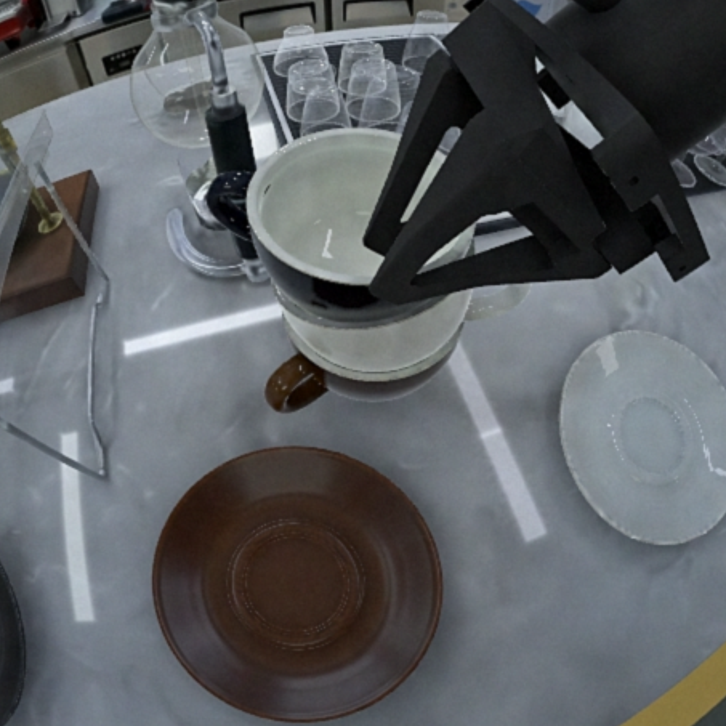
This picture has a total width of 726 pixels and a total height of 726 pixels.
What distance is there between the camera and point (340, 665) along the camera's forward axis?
20.2cm

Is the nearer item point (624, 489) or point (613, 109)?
point (613, 109)

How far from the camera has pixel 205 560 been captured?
0.229m

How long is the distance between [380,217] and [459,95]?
54 millimetres

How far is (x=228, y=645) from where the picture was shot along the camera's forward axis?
206 millimetres

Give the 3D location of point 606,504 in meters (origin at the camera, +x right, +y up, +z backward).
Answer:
(0.143, -0.087, -0.235)

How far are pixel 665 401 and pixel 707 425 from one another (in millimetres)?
41

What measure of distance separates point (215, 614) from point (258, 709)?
0.058 metres

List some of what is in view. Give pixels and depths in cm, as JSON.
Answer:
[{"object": "glass siphon coffee maker", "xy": [188, 60], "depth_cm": 22.2}, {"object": "brown saucer", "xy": [345, 576], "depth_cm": 22.9}, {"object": "white cup", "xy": [406, 345], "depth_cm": 20.2}, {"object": "white saucer", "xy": [675, 459], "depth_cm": 25.6}]

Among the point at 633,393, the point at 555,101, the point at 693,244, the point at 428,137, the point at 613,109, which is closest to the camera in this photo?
the point at 613,109

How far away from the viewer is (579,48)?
8.4cm

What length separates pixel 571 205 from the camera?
10.2 centimetres

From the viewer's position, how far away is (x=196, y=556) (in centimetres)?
22.7

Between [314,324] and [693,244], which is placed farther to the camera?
[314,324]

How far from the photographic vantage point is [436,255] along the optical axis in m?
0.226

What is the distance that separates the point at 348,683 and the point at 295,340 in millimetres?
185

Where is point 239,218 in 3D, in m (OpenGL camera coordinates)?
(-0.065, 0.075, -0.223)

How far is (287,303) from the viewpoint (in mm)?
210
